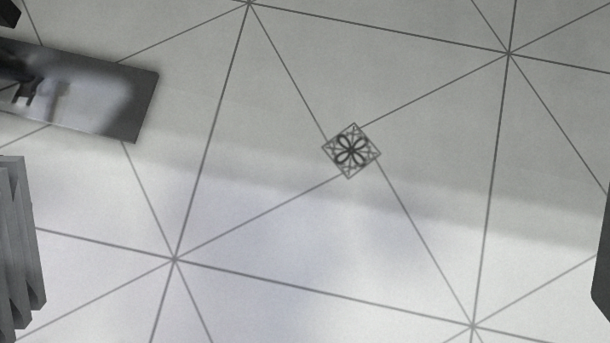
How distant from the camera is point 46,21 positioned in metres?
1.057

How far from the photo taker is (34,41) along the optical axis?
3.433 ft

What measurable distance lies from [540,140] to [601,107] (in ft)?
0.412

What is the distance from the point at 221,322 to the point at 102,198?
279mm

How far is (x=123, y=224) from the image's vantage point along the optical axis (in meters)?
0.956

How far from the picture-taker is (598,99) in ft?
3.288

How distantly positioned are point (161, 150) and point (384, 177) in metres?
0.371

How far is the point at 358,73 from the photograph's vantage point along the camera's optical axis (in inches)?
40.20

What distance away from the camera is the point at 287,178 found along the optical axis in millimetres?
972

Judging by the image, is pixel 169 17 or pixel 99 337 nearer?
pixel 99 337

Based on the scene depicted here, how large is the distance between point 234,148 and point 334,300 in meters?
0.295

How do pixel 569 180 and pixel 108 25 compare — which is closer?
pixel 569 180

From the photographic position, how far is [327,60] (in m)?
1.029

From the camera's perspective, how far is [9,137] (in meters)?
0.998

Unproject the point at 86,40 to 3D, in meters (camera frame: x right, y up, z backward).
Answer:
(-0.385, 0.232, -1.046)

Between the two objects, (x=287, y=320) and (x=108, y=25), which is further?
(x=108, y=25)

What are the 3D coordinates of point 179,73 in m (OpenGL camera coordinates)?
(-0.217, 0.170, -1.026)
